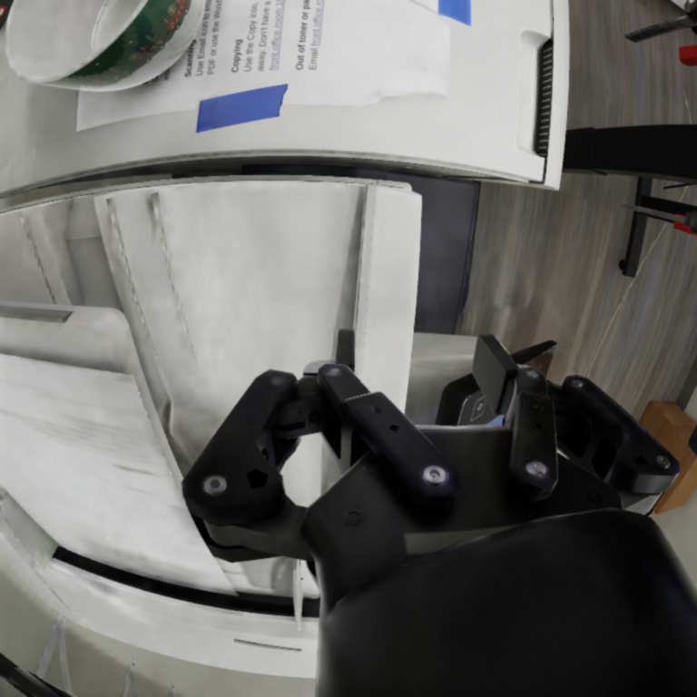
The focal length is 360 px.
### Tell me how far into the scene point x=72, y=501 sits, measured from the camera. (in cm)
19 cm

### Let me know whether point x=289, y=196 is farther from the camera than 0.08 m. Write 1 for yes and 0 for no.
1

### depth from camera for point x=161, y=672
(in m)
0.78 m

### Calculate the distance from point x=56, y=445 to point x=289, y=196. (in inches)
8 in

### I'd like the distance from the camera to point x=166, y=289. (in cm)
20 cm

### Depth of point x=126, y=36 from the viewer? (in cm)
11 cm

